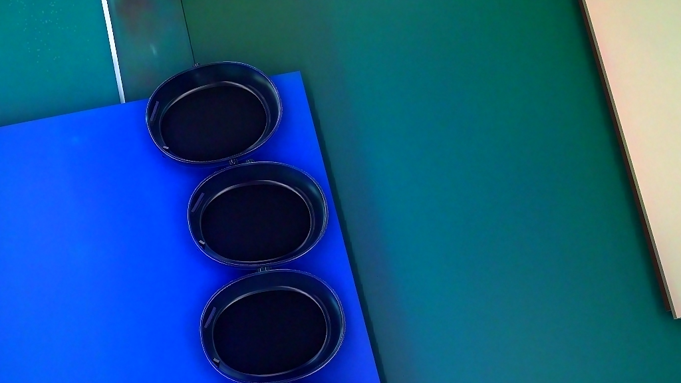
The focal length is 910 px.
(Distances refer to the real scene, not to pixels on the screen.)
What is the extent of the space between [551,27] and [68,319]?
17.57 inches

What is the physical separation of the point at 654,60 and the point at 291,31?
11.57 inches

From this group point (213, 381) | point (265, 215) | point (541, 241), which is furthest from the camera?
point (541, 241)

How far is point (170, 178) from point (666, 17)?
0.424m

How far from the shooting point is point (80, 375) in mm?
599

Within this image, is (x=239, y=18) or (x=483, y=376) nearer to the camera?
(x=483, y=376)

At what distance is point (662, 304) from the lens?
693 mm

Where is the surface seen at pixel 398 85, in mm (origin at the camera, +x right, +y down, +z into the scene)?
(46, -84, 727)

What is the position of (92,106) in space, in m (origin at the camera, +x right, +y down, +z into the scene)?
(-0.187, -0.064, 0.690)

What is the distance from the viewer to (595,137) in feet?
2.401

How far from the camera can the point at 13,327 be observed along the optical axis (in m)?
0.604

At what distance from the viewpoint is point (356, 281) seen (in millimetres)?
672

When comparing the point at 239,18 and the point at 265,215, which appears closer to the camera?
the point at 265,215

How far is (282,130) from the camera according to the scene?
67.6 centimetres

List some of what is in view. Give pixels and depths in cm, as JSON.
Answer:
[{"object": "black oval shell", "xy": [215, 98], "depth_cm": 67.5}]

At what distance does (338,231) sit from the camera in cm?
65.7

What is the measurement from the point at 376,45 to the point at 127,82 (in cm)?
19.8

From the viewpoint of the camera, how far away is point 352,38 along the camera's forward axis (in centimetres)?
73.6
